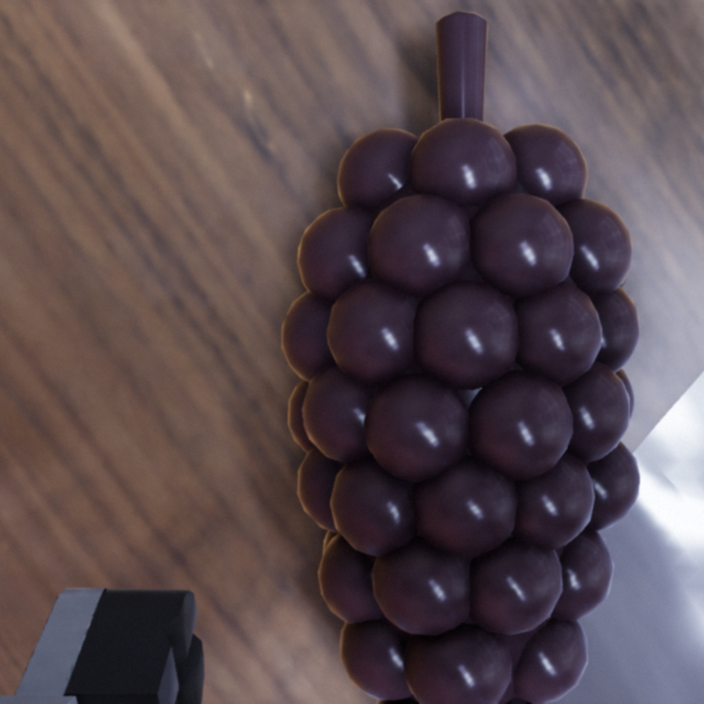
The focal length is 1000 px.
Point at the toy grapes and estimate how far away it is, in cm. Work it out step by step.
Pixel: (487, 398)
Edge pixels: (286, 358), (630, 356)
Size in pixels = √((630 − 286)² + (358 − 356)²) = 344 px
Real size ≈ 5.7 cm
Depth = focal length × real size / size in pixels = 1000 × 5.7 / 344 = 16.6 cm
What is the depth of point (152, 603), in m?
0.111
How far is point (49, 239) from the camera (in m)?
0.210
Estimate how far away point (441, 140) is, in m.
0.157
